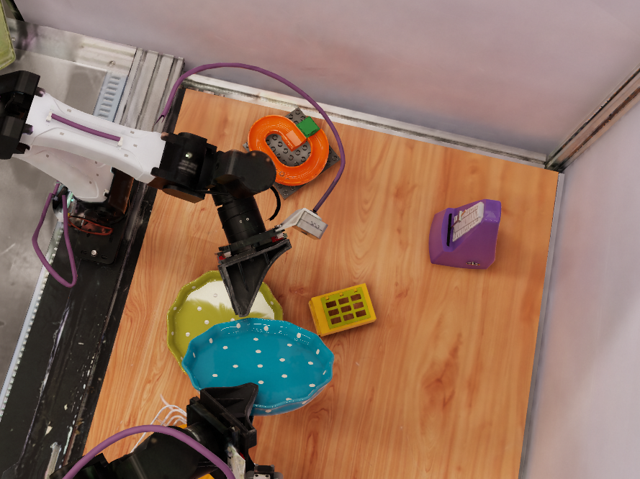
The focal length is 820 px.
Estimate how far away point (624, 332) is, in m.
1.102
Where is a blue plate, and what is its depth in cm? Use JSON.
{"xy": [208, 362], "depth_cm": 109.1}
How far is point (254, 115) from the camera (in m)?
1.521
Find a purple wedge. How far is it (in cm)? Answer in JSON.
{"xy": [470, 245], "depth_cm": 135.7}
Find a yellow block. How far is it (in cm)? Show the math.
Position in the image: (320, 304)
Endpoints: (312, 318), (371, 301)
Apparent span = √((371 - 312)² + (318 - 301)²) = 61 px
Physical span ≈ 10.4 cm
Distance = focal length × physical span / apparent span = 820 × 10.4 / 61 = 139.8 cm
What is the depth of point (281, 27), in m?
1.354
